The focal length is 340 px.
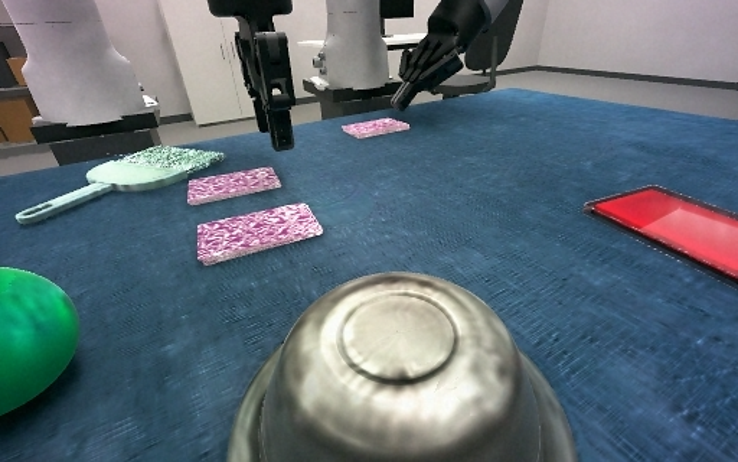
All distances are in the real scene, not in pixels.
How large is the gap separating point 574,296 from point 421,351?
135 millimetres

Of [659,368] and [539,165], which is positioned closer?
[659,368]

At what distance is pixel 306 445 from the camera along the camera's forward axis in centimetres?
10.1

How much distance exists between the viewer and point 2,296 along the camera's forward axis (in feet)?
0.45

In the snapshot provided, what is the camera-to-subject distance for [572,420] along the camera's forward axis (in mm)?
141

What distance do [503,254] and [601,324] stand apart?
7.2cm

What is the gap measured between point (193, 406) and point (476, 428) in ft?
0.41

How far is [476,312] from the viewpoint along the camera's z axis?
0.425 feet

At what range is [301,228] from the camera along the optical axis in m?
0.27

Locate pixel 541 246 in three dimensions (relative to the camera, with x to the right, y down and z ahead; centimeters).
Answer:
(12.4, 1.1, 24.8)

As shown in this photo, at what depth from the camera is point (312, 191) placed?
0.34 meters

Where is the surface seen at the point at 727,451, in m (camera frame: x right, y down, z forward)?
(0.135, 0.083, 0.129)

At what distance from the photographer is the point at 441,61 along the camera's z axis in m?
0.48

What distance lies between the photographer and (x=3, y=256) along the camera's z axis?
26.4 cm

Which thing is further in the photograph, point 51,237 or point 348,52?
point 348,52

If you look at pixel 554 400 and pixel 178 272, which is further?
pixel 178 272

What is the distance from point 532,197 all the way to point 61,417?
347 millimetres
